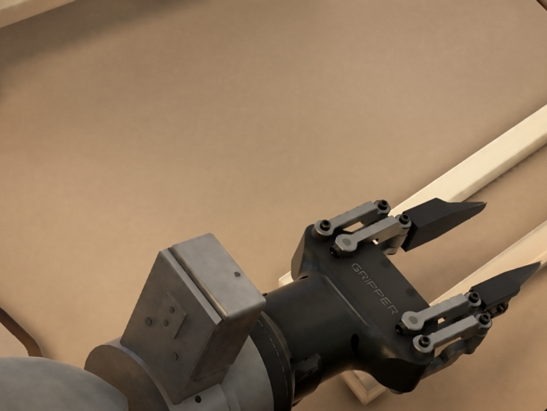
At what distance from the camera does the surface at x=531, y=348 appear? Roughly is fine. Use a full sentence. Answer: In camera coordinates, the surface at x=531, y=348 has a depth of 0.71 meters.
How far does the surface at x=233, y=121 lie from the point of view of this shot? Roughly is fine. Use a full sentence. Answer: The scene depth at the surface at x=233, y=121 is 0.79 meters.
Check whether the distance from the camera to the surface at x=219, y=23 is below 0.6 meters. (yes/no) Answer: No
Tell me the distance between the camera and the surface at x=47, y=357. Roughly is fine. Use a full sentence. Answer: The distance between the lens and the surface at x=47, y=357 is 0.72 meters.
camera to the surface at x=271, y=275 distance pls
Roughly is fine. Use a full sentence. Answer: The scene depth at the surface at x=271, y=275 is 0.74 meters.
